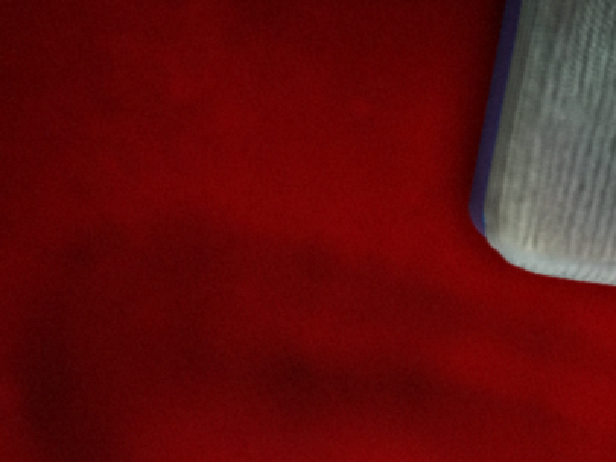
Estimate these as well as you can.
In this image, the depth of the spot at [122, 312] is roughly 20.0 cm.
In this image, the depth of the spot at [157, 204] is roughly 19.7 cm.
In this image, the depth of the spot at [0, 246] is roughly 19.7 cm.
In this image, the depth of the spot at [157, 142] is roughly 19.6 cm.
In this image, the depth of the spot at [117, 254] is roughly 19.8 cm.
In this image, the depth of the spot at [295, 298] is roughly 20.2 cm.
